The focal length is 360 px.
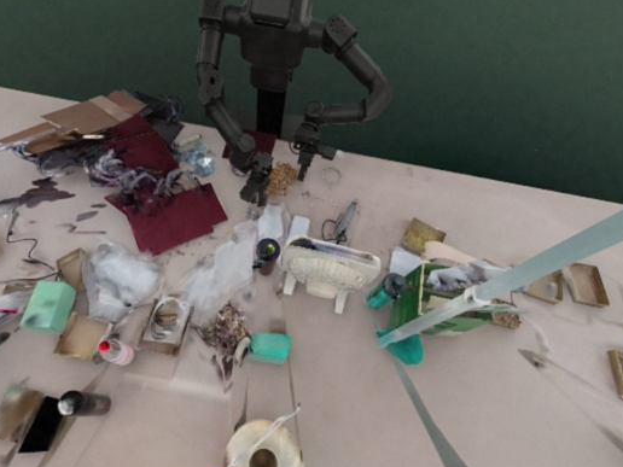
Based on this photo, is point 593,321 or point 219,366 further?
point 593,321

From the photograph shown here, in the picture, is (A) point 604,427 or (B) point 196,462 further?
(A) point 604,427

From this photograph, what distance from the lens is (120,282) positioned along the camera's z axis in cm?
122.7

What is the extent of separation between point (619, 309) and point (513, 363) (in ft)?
1.766

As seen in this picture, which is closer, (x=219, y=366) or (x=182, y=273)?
(x=219, y=366)

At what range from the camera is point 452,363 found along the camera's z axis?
53.50 inches

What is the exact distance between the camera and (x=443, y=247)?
1304 millimetres

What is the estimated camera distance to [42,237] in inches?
50.87

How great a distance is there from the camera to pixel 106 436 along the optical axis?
104.6 cm

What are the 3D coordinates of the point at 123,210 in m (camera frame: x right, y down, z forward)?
(-0.766, -0.094, 1.350)

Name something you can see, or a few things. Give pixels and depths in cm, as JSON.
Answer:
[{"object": "teal block", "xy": [277, 352], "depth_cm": 111.9}]

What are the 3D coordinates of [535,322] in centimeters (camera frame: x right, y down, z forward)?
(83.7, 34.2, 149.2)

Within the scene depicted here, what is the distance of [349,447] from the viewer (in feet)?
3.841

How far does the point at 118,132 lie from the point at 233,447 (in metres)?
1.308

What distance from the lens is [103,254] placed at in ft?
4.146

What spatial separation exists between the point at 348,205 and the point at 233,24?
2.793 ft

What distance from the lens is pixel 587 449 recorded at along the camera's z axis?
130.9 cm

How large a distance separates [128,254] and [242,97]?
1913mm
